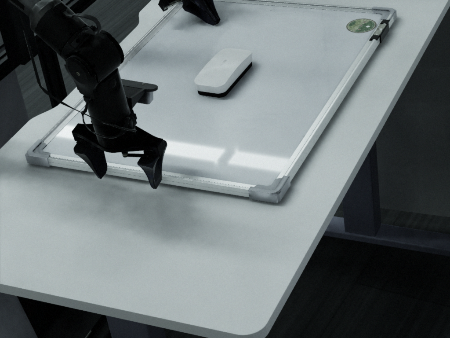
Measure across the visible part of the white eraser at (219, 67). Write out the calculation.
True size ≈ 6.6 cm
Opposite edges: (210, 59), (237, 83)
Apparent size = √((237 − 210)² + (83 − 59)²) = 36 px
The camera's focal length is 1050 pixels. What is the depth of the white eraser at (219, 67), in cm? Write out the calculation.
Distance = focal length × true size ÷ apparent size = 1050 × 6.6 ÷ 36 = 192.5 cm
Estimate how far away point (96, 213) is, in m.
1.57
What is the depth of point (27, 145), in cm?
176.0
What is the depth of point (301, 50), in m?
1.87
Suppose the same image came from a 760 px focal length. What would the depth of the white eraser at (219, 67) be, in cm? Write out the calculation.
Distance = focal length × true size ÷ apparent size = 760 × 6.6 ÷ 36 = 139.3 cm
